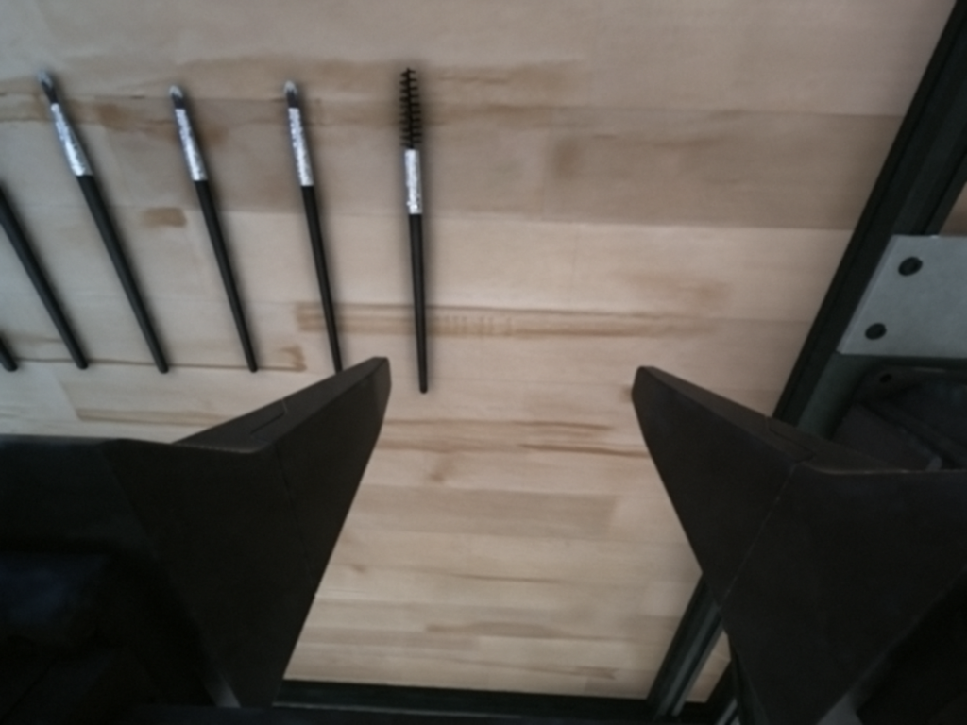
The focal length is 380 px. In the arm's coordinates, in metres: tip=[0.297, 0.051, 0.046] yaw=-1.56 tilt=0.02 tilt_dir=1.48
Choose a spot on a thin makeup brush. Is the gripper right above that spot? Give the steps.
Thin makeup brush: pixel (16, 229)
Where the gripper would land: (506, 285)
Offset right in the picture ≈ -0.244 m
Offset up in the picture ≈ 0.020 m
Picture right, in the arm's axes = (cos(yaw), sin(yaw)) = (cos(-1.56), sin(-1.56)) = (0.011, -1.000)
Picture up, in the arm's axes = (-sin(yaw), cos(yaw)) = (1.000, 0.011)
Move = offset right × picture right + offset up × picture up = -0.244 × (0.011, -1.000) + 0.020 × (1.000, 0.011) = (0.017, 0.244) m
New position = tip + move = (0.297, 0.051) + (0.017, 0.244) = (0.314, 0.295) m
Length of the move = √(0.017² + 0.244²) = 0.245 m
Lined up (within 0.02 m)? 0.245 ≥ 0.02, so no
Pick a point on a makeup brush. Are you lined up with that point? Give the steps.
Makeup brush: pixel (98, 212)
Where the gripper would land: (506, 285)
Offset right in the picture ≈ -0.197 m
Offset up in the picture ≈ 0.029 m
Picture right, in the arm's axes = (cos(yaw), sin(yaw)) = (cos(-1.56), sin(-1.56)) = (0.011, -1.000)
Picture up, in the arm's axes = (-sin(yaw), cos(yaw)) = (1.000, 0.011)
Move = offset right × picture right + offset up × picture up = -0.197 × (0.011, -1.000) + 0.029 × (1.000, 0.011) = (0.027, 0.197) m
New position = tip + move = (0.297, 0.051) + (0.027, 0.197) = (0.324, 0.248) m
Length of the move = √(0.027² + 0.197²) = 0.199 m
Lined up (within 0.02 m)? 0.199 ≥ 0.02, so no
